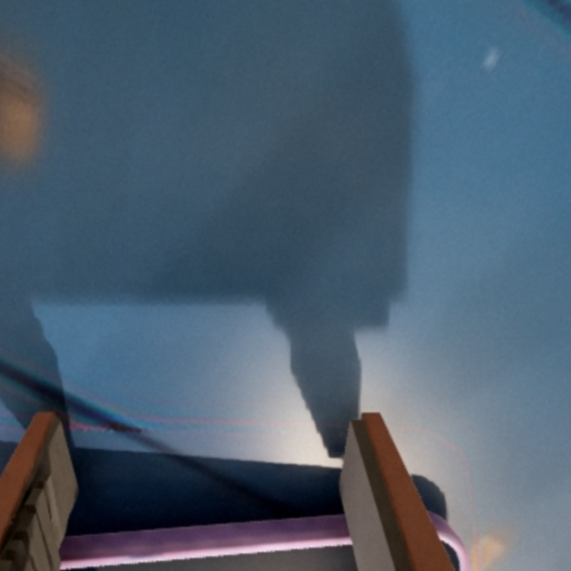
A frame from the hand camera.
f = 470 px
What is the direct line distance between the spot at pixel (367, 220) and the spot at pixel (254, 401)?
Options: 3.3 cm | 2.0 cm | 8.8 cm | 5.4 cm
5.4 cm
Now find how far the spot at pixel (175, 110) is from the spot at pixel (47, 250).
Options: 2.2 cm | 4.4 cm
4.4 cm
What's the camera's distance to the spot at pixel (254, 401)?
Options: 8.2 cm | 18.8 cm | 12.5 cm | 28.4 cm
12.5 cm
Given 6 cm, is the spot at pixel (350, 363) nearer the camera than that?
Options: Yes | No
No
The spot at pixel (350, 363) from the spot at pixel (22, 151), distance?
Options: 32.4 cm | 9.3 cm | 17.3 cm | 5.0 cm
9.3 cm
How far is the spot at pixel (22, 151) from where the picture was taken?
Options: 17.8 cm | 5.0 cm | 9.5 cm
9.5 cm
